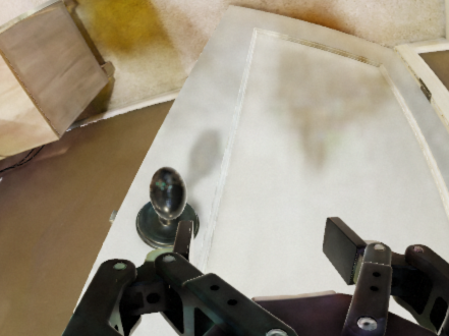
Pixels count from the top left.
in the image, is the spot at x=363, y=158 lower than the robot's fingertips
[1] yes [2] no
2
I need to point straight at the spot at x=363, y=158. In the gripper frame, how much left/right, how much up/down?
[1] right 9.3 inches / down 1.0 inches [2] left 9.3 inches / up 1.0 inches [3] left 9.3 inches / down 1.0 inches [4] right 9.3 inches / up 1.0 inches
1
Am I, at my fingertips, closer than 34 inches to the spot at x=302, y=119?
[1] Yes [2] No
1
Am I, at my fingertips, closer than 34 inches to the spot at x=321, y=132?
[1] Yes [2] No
1
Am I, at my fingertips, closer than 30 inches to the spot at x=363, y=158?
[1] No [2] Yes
2
